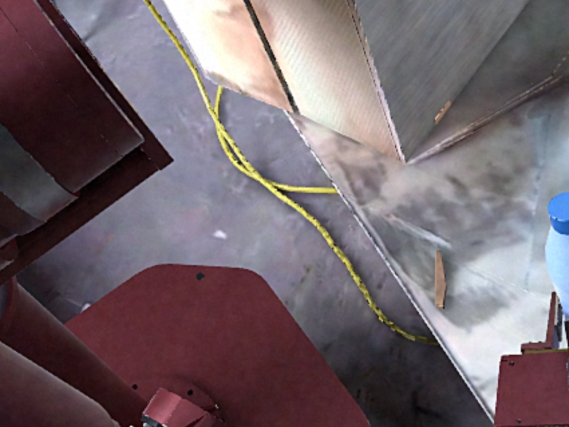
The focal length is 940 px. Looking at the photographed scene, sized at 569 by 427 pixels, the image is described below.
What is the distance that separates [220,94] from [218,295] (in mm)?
663

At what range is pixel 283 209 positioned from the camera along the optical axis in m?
1.76

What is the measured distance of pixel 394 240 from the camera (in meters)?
1.03

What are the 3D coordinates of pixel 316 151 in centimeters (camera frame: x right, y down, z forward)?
(3.9, -7.5, 113.5)

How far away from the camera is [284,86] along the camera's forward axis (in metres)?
1.14

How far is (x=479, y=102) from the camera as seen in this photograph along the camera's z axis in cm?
110.3

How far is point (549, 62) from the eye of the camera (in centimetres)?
110.5

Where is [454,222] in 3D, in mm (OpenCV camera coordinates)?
(187, 10, 1025)

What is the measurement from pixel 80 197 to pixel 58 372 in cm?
66.3

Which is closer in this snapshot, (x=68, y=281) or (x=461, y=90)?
(x=461, y=90)

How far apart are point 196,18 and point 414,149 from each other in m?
0.30

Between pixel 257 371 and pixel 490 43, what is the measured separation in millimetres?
548

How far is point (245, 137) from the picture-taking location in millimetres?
1881

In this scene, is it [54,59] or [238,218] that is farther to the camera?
[238,218]

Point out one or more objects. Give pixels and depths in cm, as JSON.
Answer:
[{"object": "yellow hose", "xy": [375, 309], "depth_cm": 157.6}]

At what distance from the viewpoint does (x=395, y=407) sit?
4.866ft

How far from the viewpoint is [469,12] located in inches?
41.57

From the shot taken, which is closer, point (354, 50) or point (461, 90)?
point (354, 50)
